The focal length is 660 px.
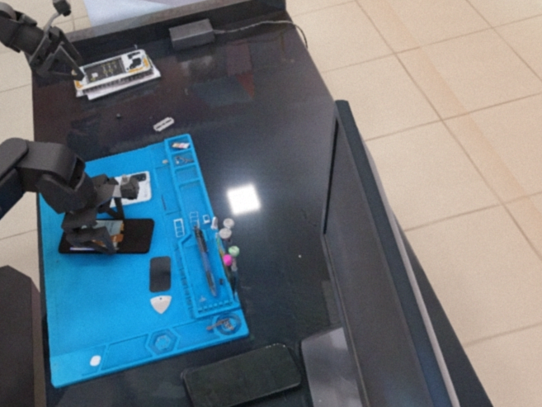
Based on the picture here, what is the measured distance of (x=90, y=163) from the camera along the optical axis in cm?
125.7

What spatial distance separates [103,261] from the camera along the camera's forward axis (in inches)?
43.42

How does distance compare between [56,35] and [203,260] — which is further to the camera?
[56,35]

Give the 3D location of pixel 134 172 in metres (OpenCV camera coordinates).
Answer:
(-0.258, -0.058, 1.232)

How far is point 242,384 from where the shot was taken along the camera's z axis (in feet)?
3.083

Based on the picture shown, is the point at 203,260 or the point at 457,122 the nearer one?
the point at 203,260

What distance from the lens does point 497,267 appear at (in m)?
1.941

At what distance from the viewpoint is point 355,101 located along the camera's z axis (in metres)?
2.436

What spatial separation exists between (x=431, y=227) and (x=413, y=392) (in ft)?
4.771

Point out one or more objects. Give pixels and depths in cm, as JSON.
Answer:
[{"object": "black power adapter", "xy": [186, 38], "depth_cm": 144.9}, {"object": "blue silicone repair mat", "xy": [96, 295], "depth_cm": 106.0}, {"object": "black computer monitor", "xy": [379, 361], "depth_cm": 75.6}, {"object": "black smartphone", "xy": [207, 396], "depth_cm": 93.0}]

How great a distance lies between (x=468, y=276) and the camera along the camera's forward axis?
6.325 feet

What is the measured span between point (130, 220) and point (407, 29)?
1.868m

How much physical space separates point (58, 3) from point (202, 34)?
34.0cm

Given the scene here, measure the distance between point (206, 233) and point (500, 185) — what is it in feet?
4.274

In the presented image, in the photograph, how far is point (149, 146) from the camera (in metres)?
1.270

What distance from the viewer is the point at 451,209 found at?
2.087 metres

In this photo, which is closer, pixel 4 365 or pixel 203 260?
pixel 203 260

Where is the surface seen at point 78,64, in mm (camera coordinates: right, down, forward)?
(-400, -289, 1349)
